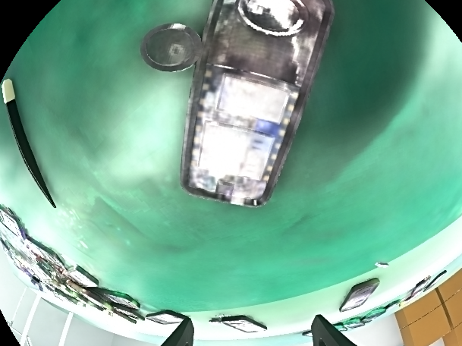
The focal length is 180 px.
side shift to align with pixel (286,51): 1.0cm right
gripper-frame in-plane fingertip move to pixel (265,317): 3.0cm right, then 17.1cm down
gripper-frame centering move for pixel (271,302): 3.1cm right, then 9.7cm down
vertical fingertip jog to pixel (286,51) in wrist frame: 13.6cm up
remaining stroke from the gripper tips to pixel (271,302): 9.5cm
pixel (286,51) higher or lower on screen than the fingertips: higher
